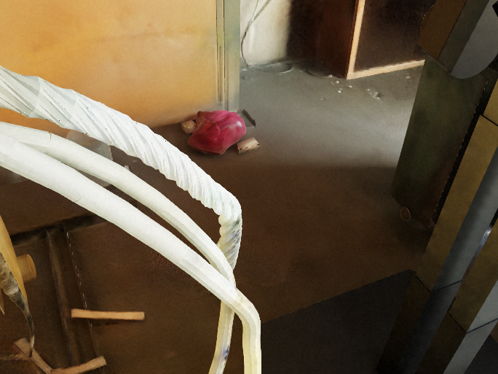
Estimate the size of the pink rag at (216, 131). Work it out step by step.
True span ~ 22.2 cm
Opposite edges: (197, 125), (240, 139)
Apparent span = sqrt((240 - 197)**2 + (139 - 125)**2) = 45 px
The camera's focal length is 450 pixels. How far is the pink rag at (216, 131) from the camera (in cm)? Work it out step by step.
Depth = focal length * true span / apparent span = 450 * 22.2 / 45 = 222.0 cm
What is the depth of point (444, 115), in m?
1.42
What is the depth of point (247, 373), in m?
0.35
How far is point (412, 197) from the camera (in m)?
1.66
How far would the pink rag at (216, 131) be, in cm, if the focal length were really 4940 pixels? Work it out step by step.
Depth = focal length * true span / apparent span = 4940 * 22.2 / 45 = 2437.1 cm
